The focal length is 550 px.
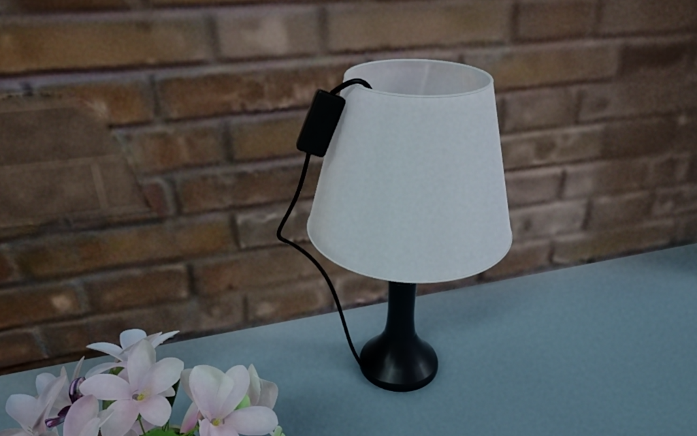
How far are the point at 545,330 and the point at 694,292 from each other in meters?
0.264

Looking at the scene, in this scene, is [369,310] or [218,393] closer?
[218,393]

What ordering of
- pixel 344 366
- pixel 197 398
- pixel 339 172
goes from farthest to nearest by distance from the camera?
pixel 344 366
pixel 339 172
pixel 197 398

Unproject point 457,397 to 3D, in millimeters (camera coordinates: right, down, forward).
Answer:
(127, 209, 639)

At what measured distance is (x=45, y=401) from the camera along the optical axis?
0.412m

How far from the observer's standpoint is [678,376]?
667 millimetres

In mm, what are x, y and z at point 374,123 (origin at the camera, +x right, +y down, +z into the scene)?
(22, -83, 481)

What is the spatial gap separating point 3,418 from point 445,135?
1.882ft

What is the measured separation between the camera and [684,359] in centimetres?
69.3

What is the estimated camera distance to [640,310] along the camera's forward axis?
779mm

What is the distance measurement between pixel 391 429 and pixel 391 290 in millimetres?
151

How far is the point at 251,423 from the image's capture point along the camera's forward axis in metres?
0.395

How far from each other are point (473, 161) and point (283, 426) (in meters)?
0.353

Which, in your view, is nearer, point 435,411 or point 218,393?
point 218,393

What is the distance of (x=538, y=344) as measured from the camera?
71.9 cm

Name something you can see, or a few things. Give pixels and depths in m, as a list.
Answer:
- potted pink flowers (212, 397): 0.394 m

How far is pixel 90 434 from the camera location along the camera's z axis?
358 millimetres

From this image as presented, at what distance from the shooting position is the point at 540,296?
81.2 centimetres
